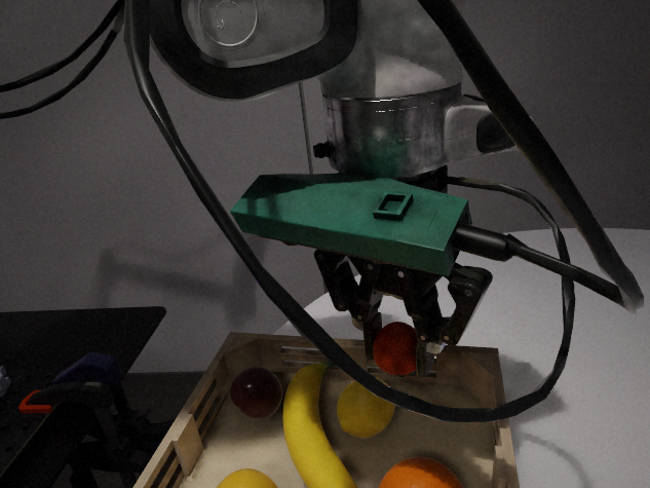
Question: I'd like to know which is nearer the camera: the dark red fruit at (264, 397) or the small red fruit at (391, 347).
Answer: The small red fruit

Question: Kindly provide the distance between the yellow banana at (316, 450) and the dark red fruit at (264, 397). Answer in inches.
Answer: 3.3 inches

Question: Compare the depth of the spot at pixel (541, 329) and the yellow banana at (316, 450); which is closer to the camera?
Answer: The yellow banana at (316, 450)

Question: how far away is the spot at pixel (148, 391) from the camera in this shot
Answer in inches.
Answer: 63.4 inches

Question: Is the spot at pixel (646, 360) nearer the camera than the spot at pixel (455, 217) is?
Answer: No

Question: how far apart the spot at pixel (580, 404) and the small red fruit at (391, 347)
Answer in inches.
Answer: 9.5 inches

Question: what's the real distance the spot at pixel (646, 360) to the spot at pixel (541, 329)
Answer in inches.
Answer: 4.3 inches

